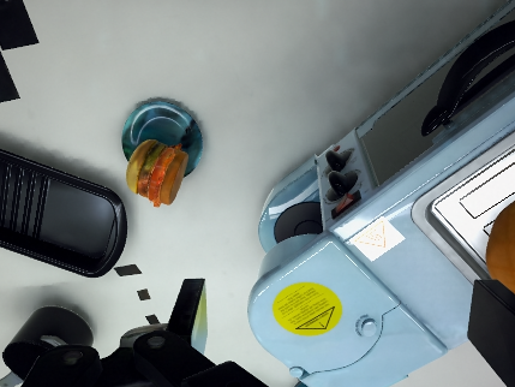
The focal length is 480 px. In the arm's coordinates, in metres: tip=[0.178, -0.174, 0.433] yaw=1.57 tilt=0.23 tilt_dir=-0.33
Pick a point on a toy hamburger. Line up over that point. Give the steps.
Toy hamburger: at (157, 165)
Spot straight below the gripper: (304, 53)
Error right in the image: about -0.162 m
Error up in the image: about -0.108 m
Image right, in the arm's axes = (cos(yaw), sin(yaw)) = (cos(1.57), sin(1.57)) = (0.001, 1.000)
Image up, in the arm's axes = (-sin(yaw), cos(yaw)) = (-1.000, 0.001)
Move = error right * image right + error up * image up = -0.162 * (0.001, 1.000) + (-0.108) * (-1.000, 0.001) = (0.108, -0.162) m
Target = tip + move = (0.178, -0.174) + (0.108, -0.162) = (0.286, -0.336) m
Length of the move = sqrt(0.108^2 + (-0.162)^2) = 0.195 m
Lined up before the move (within 0.02 m)? 0.195 >= 0.02, so no
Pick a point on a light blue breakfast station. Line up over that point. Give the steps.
Light blue breakfast station: at (354, 249)
Spot straight below the gripper: (304, 53)
Error right in the image: about 0.045 m
Error up in the image: about -0.128 m
Image right, in the arm's axes = (cos(yaw), sin(yaw)) = (cos(1.57), sin(1.57)) = (0.001, 1.000)
Image up, in the arm's axes = (-sin(yaw), cos(yaw)) = (-1.000, 0.001)
Move = error right * image right + error up * image up = 0.045 * (0.001, 1.000) + (-0.128) * (-1.000, 0.001) = (0.128, 0.045) m
Target = tip + move = (0.178, -0.174) + (0.128, 0.045) = (0.306, -0.129) m
Length of the move = sqrt(0.128^2 + 0.045^2) = 0.136 m
Lined up before the move (within 0.02 m)? 0.136 >= 0.02, so no
